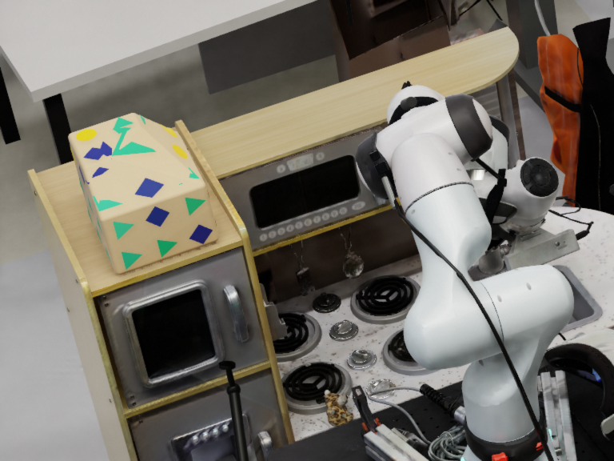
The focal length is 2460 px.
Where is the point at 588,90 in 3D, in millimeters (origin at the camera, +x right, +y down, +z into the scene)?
(536, -266, 4693)

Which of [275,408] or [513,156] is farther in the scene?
[513,156]

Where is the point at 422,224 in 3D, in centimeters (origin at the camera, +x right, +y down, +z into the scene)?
(16.9, -0.9, 360.5)

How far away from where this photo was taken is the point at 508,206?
4.108 metres

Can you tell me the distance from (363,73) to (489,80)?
1.477m

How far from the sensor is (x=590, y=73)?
468.7 centimetres

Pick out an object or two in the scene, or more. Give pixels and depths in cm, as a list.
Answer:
- leopard print doll (340, 411): 425.6 cm
- toy appliance door (158, 326): 403.0 cm
- grey cable (455, 440): 394.1 cm
- hanging utensil (353, 261): 451.4 cm
- hanging spatula (299, 273): 447.9 cm

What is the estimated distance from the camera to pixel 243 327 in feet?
13.289

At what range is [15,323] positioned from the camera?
561.7 cm

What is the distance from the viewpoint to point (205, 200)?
394.2cm

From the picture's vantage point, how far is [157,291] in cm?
399.5

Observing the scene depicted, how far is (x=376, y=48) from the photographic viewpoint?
5.725m

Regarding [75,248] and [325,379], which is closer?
[75,248]

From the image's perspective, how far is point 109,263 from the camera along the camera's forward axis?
4.004 m

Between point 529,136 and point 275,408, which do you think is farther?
point 529,136

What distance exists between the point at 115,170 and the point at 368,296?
0.768 m

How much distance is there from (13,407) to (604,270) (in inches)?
59.36

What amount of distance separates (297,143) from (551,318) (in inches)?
32.16
